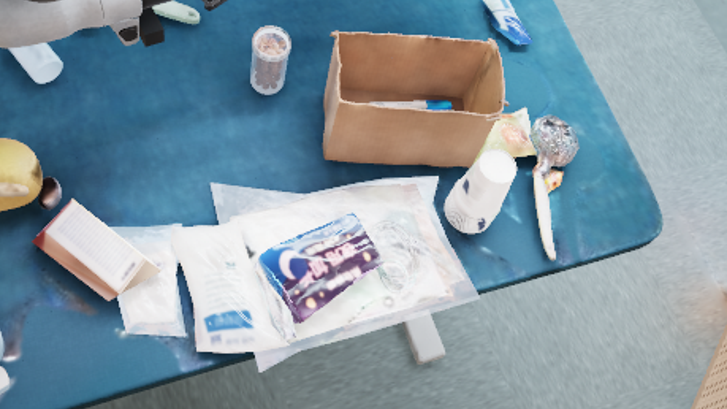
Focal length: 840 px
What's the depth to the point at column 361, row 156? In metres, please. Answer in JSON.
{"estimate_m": 1.25}
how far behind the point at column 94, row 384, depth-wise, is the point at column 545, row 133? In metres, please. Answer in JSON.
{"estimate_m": 0.23}
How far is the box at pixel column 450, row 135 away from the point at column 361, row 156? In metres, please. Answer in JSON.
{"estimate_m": 0.14}
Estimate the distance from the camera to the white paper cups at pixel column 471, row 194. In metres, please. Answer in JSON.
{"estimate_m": 1.17}
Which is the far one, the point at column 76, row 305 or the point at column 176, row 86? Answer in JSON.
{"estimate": "point at column 176, row 86"}
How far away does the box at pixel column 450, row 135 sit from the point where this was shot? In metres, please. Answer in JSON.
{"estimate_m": 1.20}
